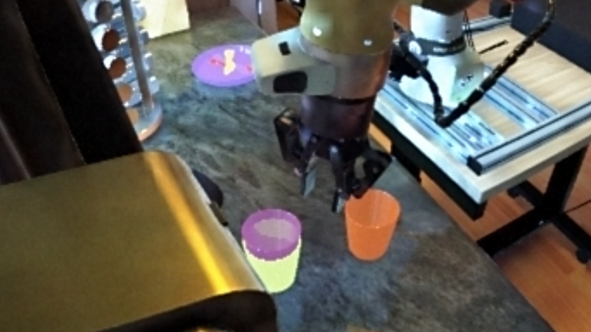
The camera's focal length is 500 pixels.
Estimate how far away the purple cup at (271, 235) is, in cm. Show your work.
Actual size ≈ 7.8 cm
Edges: (242, 235), (300, 235)
Apparent size = 300 − 242 = 58 px
Depth = focal length × actual size / apparent size = 500 × 7.8 / 58 = 67.2 cm
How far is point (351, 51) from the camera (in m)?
0.409
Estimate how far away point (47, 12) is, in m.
0.534
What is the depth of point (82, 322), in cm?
24.8
